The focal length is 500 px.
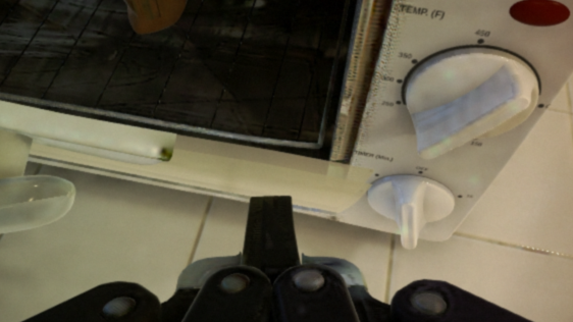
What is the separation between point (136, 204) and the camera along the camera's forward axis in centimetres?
29.7

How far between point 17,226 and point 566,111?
35.4 centimetres

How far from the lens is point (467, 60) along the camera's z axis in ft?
0.51

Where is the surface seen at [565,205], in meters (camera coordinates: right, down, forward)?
(0.171, 0.027, 0.309)

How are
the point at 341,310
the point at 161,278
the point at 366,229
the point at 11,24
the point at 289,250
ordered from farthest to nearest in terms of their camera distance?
1. the point at 11,24
2. the point at 366,229
3. the point at 161,278
4. the point at 289,250
5. the point at 341,310

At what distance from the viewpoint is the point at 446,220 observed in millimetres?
245

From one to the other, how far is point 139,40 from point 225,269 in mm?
264

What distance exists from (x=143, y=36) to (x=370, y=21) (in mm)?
200

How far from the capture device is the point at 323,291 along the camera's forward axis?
79mm

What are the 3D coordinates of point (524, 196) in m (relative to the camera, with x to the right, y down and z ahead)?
(0.147, 0.022, 0.311)

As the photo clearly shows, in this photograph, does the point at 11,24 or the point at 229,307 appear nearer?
the point at 229,307

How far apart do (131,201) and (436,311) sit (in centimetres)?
25.2

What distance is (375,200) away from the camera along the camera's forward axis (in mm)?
233

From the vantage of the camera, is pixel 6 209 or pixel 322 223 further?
pixel 322 223

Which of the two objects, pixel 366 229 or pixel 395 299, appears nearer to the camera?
pixel 395 299

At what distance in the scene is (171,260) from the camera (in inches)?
10.99

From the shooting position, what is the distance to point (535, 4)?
0.458 ft

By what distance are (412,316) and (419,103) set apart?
112mm

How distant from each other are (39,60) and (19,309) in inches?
5.83

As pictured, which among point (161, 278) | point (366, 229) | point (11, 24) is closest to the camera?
point (161, 278)

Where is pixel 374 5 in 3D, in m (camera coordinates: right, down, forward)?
(0.028, -0.049, 0.157)

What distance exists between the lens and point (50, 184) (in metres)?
0.10

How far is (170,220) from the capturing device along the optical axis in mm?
292
